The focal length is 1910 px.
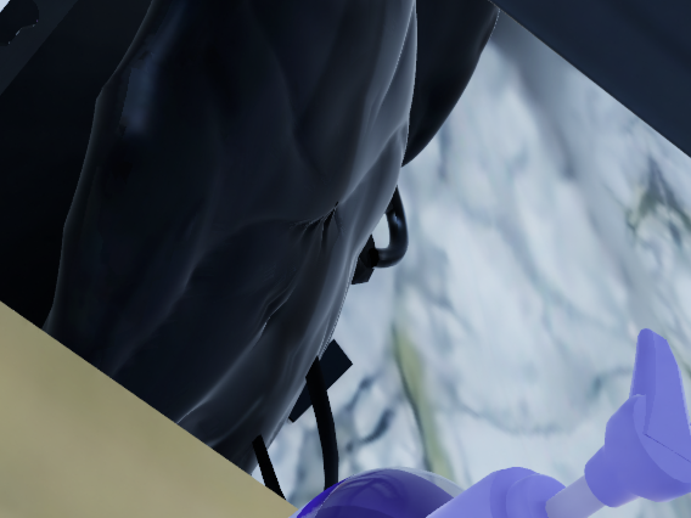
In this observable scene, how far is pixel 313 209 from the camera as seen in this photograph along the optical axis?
3.509 ft

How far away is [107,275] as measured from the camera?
0.92 metres

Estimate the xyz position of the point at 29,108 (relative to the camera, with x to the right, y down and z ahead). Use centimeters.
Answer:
(-20.2, -9.6, 122.3)

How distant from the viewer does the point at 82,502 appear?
0.55 m

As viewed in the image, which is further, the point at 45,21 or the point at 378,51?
the point at 378,51

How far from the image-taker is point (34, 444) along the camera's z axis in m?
0.55

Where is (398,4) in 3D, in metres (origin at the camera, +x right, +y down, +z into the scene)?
(0.032, -0.156, 1.168)

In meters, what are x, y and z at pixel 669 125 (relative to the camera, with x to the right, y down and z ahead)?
(0.088, -0.036, 0.516)

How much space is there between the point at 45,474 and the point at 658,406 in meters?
0.22

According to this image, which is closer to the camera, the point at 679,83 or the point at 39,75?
the point at 679,83

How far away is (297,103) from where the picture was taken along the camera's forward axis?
3.363ft

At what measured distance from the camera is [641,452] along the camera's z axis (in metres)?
0.36

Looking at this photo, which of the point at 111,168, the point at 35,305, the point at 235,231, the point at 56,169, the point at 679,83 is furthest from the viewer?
the point at 56,169

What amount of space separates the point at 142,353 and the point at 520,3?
0.49m

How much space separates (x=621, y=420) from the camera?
37.0cm

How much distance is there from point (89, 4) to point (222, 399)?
0.40 metres

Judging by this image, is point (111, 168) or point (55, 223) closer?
point (111, 168)

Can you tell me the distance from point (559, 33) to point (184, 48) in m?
0.46

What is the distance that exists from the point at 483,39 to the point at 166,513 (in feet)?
3.11

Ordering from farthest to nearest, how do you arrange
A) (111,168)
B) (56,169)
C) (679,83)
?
(56,169), (111,168), (679,83)

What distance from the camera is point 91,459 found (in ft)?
1.83

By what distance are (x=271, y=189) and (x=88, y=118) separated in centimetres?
28.0

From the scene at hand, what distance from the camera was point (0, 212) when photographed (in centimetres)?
115.3
